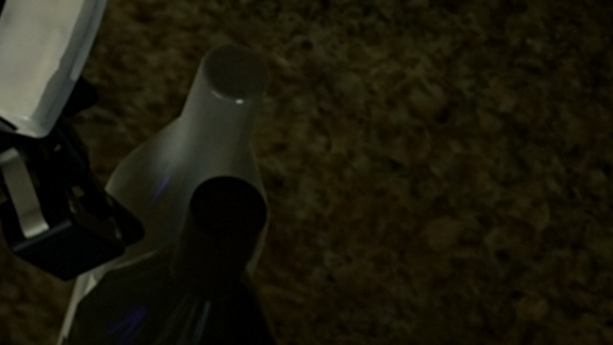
[request] Please work out how wide the bottle at (240, 216) is. Answer in centimetres. Tell me briefly.
[reply] Just about 3 cm.
[request] Depth to the bottle at (240, 216), please. Answer in centimetres. Tell me briefly.
[reply] 147 cm, roughly.
